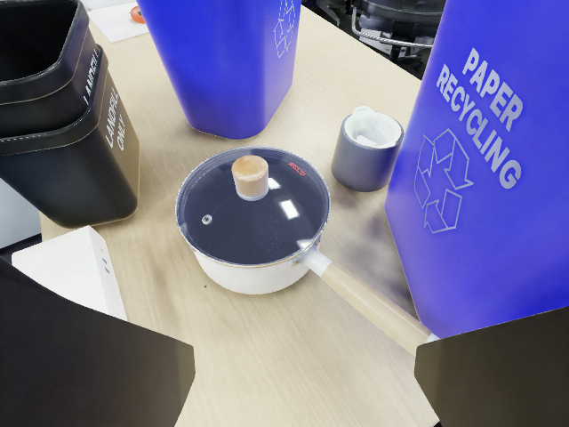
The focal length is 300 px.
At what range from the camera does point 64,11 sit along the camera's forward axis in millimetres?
346

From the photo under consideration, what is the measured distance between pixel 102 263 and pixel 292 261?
217mm

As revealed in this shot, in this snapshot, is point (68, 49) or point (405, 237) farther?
point (405, 237)

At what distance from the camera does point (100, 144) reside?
12.34 inches

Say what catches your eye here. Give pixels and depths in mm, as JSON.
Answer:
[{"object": "white saucepan", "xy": [234, 280], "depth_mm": 316}, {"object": "glass pot lid", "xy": [280, 218], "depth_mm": 298}, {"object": "dark grey cup", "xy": [346, 168], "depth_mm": 426}, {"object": "white cup insert", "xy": [380, 135], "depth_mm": 434}, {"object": "black bin", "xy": [94, 176], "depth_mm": 326}]

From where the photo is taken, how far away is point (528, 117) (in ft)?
0.534

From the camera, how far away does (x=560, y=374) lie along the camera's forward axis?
49 mm

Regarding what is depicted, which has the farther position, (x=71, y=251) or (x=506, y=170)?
(x=71, y=251)

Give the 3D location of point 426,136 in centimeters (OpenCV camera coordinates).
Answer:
(13.3, -7.2, 27.7)

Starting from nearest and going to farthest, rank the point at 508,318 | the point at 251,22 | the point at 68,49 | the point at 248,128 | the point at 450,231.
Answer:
the point at 508,318 < the point at 450,231 < the point at 68,49 < the point at 251,22 < the point at 248,128

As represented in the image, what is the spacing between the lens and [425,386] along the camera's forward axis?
3.64 inches

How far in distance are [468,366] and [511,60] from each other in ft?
0.602

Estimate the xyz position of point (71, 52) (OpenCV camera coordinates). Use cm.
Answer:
(-19.5, -14.8, 27.1)

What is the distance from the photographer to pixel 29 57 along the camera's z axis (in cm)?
37.1

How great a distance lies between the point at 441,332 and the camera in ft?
0.959

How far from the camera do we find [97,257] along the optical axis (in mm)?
325

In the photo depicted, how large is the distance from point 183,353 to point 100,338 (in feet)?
0.140

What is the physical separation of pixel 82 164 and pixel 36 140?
4.4cm
